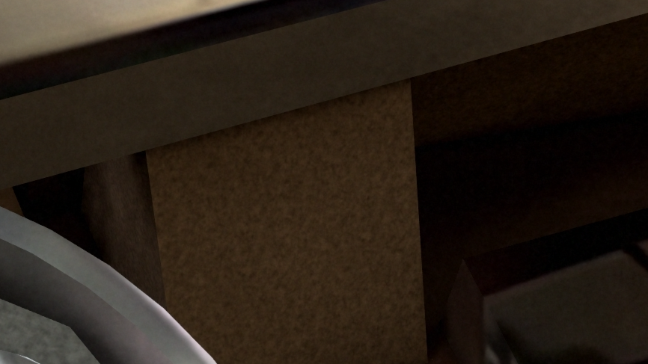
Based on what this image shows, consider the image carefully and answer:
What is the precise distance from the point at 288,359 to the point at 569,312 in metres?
0.140

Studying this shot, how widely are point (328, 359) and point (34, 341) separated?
0.423 meters

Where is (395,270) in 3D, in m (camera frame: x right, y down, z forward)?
(0.036, 0.044, 0.969)

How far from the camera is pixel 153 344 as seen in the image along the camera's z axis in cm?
55.5

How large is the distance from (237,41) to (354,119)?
0.338 feet

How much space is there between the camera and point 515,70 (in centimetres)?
105.0

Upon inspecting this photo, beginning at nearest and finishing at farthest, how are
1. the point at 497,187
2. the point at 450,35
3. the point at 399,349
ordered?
the point at 450,35
the point at 399,349
the point at 497,187

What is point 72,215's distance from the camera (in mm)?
1022

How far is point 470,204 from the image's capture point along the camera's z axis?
3.495 ft

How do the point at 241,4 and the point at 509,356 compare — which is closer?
the point at 241,4

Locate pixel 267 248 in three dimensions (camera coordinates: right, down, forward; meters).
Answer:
(-0.027, 0.032, 0.931)

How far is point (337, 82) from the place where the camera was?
89.9cm

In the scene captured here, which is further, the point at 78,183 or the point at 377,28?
the point at 78,183

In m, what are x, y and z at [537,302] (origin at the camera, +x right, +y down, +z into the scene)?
(0.105, 0.059, 0.959)

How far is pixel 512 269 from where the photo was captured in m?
0.968

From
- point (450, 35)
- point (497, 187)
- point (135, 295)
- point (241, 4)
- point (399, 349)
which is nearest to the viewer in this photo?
point (135, 295)

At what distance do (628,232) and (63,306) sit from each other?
0.476 metres

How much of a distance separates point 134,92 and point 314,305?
171 millimetres

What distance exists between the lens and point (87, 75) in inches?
32.20

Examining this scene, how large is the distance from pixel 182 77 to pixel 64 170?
7.0 cm

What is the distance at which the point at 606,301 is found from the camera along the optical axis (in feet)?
3.166

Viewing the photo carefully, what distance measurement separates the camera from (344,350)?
0.974 metres

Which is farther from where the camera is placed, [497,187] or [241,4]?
[497,187]
